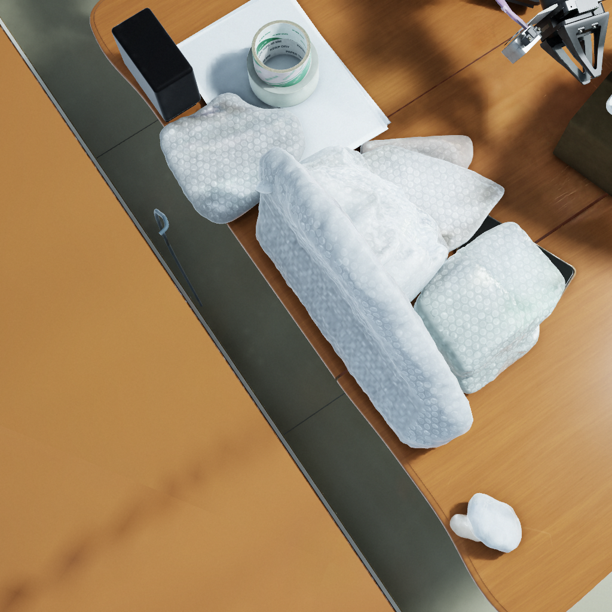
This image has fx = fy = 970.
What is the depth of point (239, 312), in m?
2.200
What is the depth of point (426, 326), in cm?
131.4
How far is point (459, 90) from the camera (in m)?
1.507
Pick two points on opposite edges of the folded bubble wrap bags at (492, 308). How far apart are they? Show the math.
Actual size ~ 17.9 cm
Opposite edges: (450, 256), (527, 351)
Apparent size = sqrt((527 - 450)**2 + (351 - 256)**2) = 122 px
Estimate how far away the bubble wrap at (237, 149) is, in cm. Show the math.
Actual size ~ 20.6 cm
Opposite edges: (179, 184), (296, 116)
Apparent size = sqrt((296 - 179)**2 + (184 - 116)**2) = 135 px
Distance from the camera = focal length * actual size / apparent size = 970 * 20.6 / 135 = 148.0 cm
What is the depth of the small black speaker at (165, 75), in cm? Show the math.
Actual size ~ 15.5 cm
Opposite edges: (126, 19), (188, 108)
Apparent size = sqrt((188 - 126)**2 + (108 - 19)**2) = 108 px
Distance from the camera = focal length * actual size / apparent size = 970 * 15.5 / 108 = 139.2 cm
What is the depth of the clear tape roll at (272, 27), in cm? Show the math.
Actual size ~ 9.7 cm
Opposite edges: (281, 19), (281, 87)
Apparent size = 87 - 19 = 68 px
Distance from the camera = focal length * actual size / apparent size = 970 * 9.7 / 68 = 138.4 cm
